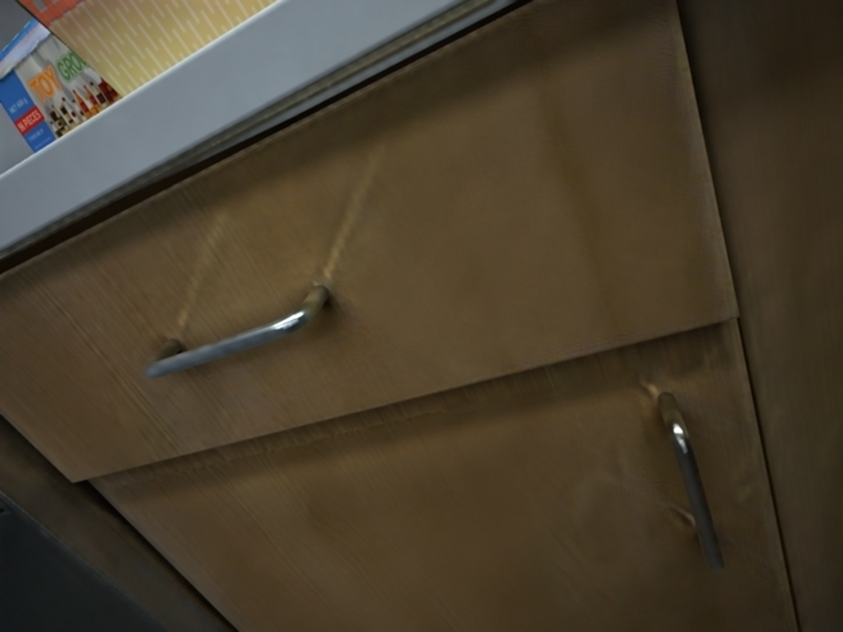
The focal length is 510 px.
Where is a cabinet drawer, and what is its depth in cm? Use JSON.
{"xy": [592, 188], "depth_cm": 20.5}
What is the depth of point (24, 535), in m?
0.380
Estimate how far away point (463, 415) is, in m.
0.290
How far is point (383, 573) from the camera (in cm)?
38.7
